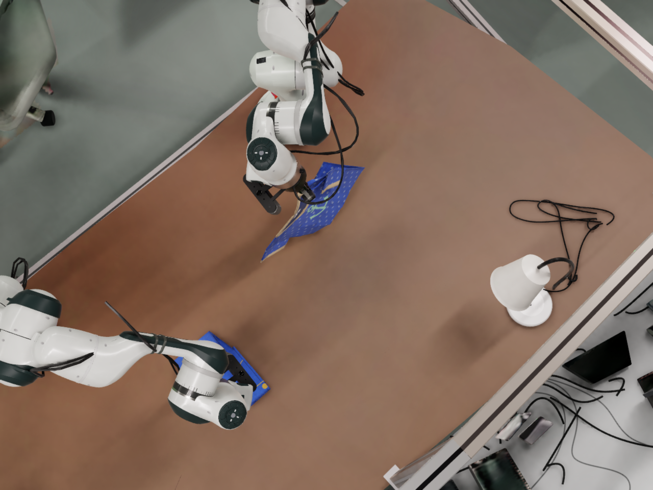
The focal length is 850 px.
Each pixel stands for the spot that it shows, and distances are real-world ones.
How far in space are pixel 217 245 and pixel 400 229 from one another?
55.9 cm

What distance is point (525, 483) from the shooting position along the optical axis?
231.8 cm

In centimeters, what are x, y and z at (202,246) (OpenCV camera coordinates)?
(-37.8, 0.5, 258.1)

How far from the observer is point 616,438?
2401 mm

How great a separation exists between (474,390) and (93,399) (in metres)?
1.096

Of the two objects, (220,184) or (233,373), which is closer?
(233,373)

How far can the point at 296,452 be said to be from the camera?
2395mm

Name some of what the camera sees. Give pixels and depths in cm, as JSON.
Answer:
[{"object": "white desk lamp", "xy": [508, 289], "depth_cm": 220.3}]

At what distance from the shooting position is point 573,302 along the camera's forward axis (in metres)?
2.519

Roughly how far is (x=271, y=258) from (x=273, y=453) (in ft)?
1.889

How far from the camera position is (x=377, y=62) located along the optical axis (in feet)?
9.075

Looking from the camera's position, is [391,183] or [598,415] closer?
[598,415]

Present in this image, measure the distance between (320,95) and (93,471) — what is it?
4.149 ft

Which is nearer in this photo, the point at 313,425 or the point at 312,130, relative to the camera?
the point at 312,130

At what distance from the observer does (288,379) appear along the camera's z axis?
2458 millimetres

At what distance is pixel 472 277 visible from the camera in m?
2.545

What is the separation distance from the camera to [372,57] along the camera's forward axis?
9.094ft

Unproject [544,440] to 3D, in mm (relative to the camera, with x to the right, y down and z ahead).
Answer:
(617, 554, 2401)
